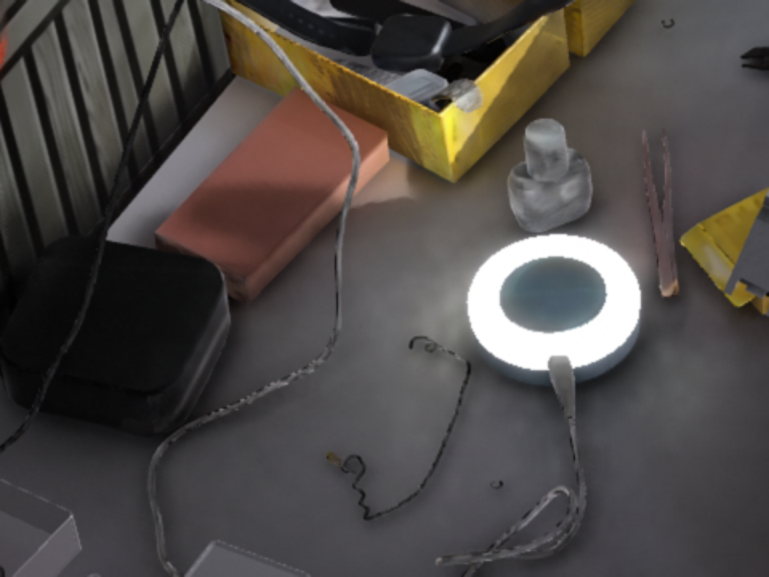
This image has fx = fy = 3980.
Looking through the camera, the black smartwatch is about 7 feet away.
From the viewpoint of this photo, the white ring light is 6 feet away.
